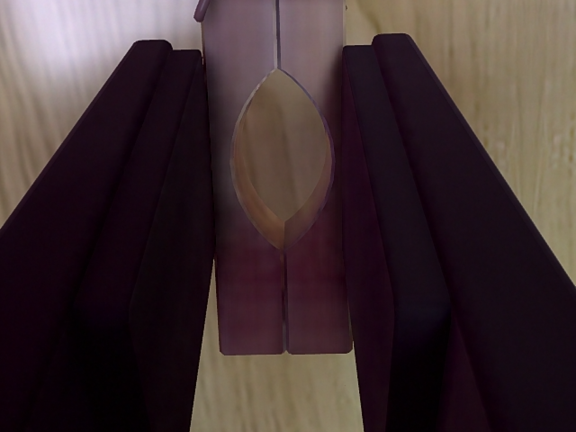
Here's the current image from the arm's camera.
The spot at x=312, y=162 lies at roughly 0.26 meters from the camera.
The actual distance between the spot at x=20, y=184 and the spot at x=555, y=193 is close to 0.21 meters.
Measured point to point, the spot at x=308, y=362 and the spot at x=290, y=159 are 0.09 meters apart.
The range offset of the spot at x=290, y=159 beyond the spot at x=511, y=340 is 0.22 meters.
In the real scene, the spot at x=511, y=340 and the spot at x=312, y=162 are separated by 0.23 meters, point to point.
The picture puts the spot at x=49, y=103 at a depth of 0.24 meters.
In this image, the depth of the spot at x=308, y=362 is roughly 0.28 meters.
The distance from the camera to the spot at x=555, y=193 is 0.28 meters.
